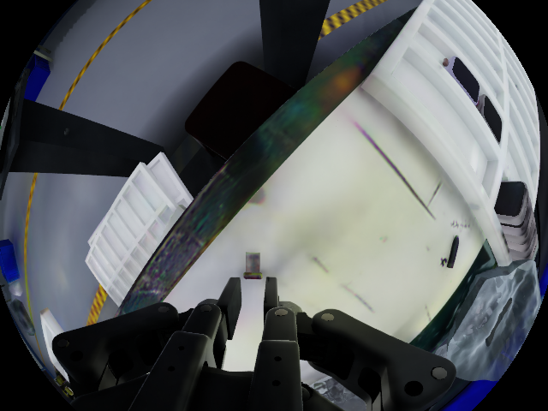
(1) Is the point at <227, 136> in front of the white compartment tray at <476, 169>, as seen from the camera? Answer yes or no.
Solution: No.
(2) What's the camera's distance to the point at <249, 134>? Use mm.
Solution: ~509 millimeters.
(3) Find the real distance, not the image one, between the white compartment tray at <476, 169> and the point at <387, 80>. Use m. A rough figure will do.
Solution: ~0.14 meters.
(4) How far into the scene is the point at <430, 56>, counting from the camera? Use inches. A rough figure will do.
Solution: ~4 inches.
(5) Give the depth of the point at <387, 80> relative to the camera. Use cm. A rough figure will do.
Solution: ~10 centimeters.
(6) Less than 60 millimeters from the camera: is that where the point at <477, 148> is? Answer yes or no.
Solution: No.
